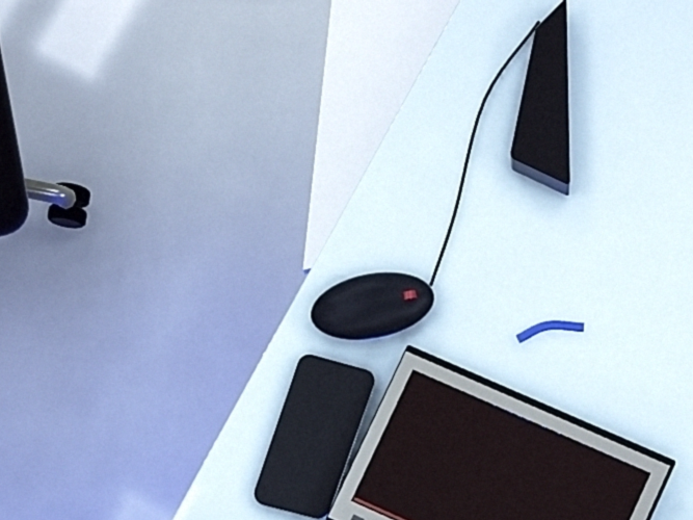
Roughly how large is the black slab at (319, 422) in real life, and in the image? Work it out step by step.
Real size ~ 16.3 cm
Opposite edges: (289, 512), (340, 361)
Apparent size = sqrt((340 - 289)**2 + (512 - 361)**2) = 159 px
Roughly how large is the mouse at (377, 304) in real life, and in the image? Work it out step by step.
Real size ~ 12.6 cm
Opposite edges: (311, 319), (433, 292)
Apparent size = sqrt((433 - 311)**2 + (319 - 292)**2) = 125 px
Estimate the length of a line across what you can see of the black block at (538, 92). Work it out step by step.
Real size ~ 16.1 cm
Opposite edges: (537, 26), (540, 182)
Apparent size = sqrt((540 - 537)**2 + (182 - 26)**2) = 156 px
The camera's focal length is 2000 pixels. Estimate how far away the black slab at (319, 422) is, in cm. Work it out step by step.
Distance from the camera = focal length * real size / apparent size = 2000 * 16.3 / 159 = 205.0 cm
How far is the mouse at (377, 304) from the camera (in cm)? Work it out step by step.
Distance from the camera = focal length * real size / apparent size = 2000 * 12.6 / 125 = 201.6 cm
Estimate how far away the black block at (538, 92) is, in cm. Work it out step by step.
Distance from the camera = focal length * real size / apparent size = 2000 * 16.1 / 156 = 206.4 cm
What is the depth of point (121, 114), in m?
2.86
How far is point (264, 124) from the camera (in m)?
2.84
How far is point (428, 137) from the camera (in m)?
2.08
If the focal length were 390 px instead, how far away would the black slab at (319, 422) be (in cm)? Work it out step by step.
Distance from the camera = focal length * real size / apparent size = 390 * 16.3 / 159 = 40.0 cm
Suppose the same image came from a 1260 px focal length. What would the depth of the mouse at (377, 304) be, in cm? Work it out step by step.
Distance from the camera = focal length * real size / apparent size = 1260 * 12.6 / 125 = 127.0 cm
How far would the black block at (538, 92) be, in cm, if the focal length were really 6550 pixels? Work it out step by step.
Distance from the camera = focal length * real size / apparent size = 6550 * 16.1 / 156 = 676.0 cm
